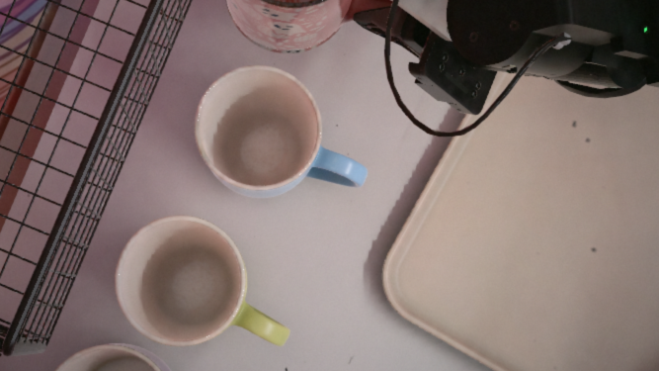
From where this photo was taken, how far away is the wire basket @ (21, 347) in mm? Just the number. 381
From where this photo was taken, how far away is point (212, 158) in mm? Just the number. 786
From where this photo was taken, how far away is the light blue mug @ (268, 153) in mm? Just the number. 823
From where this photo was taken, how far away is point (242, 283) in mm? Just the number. 714
